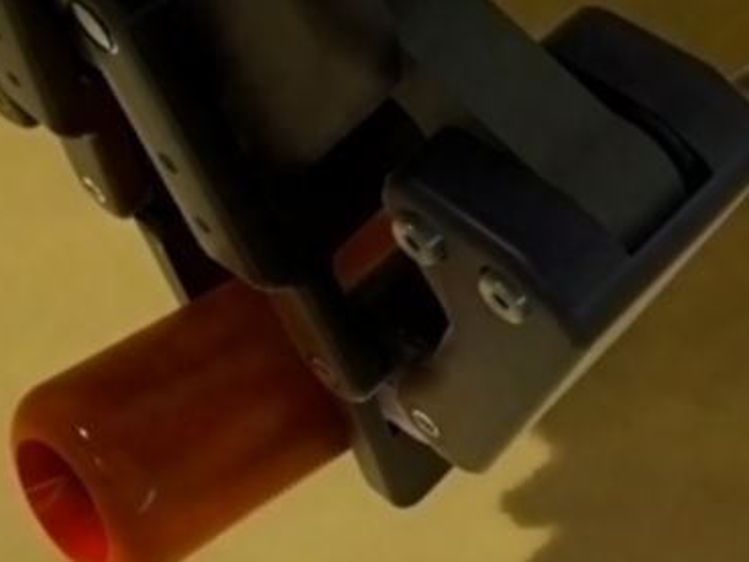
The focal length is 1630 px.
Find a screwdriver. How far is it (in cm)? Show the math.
Position in the image: (161, 469)
Edges: (111, 344), (229, 531)
Size in pixels = √((229 − 111)² + (531 − 344)²) = 221 px
True size ≈ 2.9 cm
Distance from the camera = focal length × true size ÷ size in pixels = 1630 × 2.9 ÷ 221 = 21.4 cm
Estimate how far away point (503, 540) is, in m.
0.30
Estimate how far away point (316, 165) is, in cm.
17.7
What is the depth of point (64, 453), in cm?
20.0
